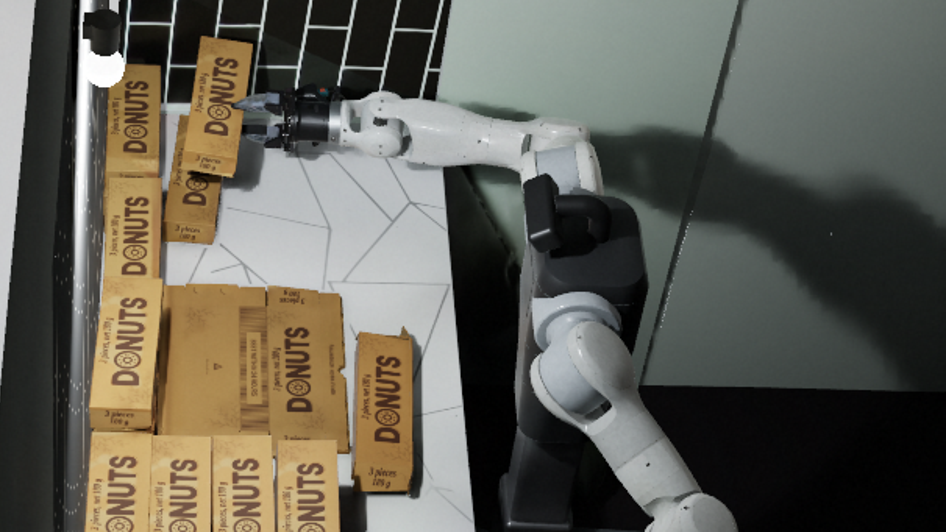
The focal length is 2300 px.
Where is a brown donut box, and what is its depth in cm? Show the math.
Pixel: (389, 406)
Endpoints: (353, 409), (413, 411)
Span in the image = sqrt((413 - 353)^2 + (411 - 409)^2) = 60 px
True span: about 10.1 cm
Distance from the camera = focal length * true span / span in the image = 2300 * 10.1 / 60 = 387.2 cm
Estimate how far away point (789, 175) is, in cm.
455.8
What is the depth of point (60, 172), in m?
2.16
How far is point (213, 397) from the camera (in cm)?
385.8
